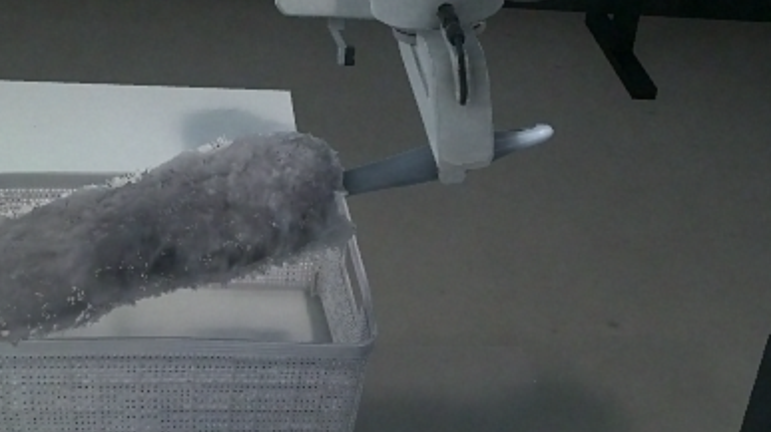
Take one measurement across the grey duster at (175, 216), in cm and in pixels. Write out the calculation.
Physical span ≈ 8.7 cm
Endpoints: (158, 165), (198, 284)
Apparent span = √((198 - 158)² + (284 - 165)²) = 126 px
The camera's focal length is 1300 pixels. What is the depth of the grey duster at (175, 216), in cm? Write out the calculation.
Distance from the camera = focal length · physical span / apparent span = 1300 · 8.7 / 126 = 89.8 cm
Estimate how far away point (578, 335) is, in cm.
265.8
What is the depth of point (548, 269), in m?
2.87
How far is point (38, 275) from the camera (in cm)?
85.1
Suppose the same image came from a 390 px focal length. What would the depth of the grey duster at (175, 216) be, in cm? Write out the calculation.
Distance from the camera = focal length · physical span / apparent span = 390 · 8.7 / 126 = 26.9 cm
